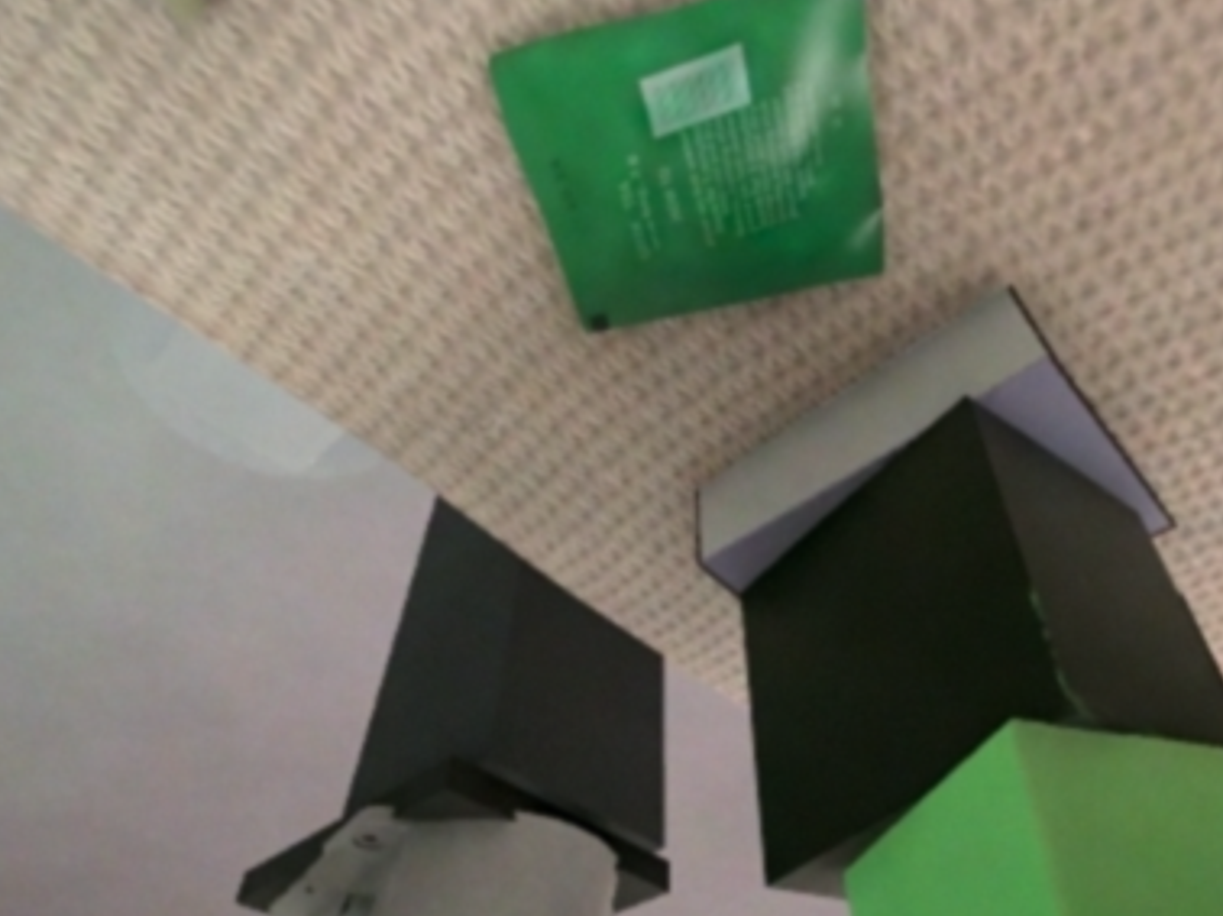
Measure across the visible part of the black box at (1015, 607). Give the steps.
Physical size ≈ 12.9 cm
Endpoints: (751, 702), (1161, 556)
Size in the image = sqrt((1161 - 751)^2 + (702 - 556)^2) = 435 px
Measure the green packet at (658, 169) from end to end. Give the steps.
Physical size ≈ 9.5 cm
Endpoints: (537, 201), (873, 113)
Size in the image = sqrt((873 - 537)^2 + (201 - 113)^2) = 347 px
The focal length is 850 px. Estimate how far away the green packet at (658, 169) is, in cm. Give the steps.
Distance from the camera = focal length * physical size / size in the image = 850 * 9.5 / 347 = 23.3 cm
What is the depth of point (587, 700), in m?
0.532
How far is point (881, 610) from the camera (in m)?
0.230
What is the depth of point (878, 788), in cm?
20.3
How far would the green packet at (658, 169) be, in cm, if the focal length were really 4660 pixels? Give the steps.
Distance from the camera = focal length * physical size / size in the image = 4660 * 9.5 / 347 = 127.6 cm
